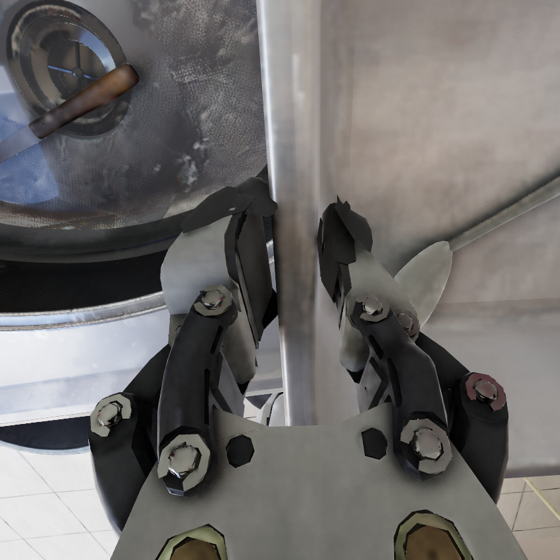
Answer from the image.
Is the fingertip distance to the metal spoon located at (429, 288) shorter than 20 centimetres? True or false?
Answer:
True.
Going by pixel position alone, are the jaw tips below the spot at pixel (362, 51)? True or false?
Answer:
True.
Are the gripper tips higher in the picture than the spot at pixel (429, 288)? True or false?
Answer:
True.
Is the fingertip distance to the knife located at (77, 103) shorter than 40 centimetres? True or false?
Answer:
True.
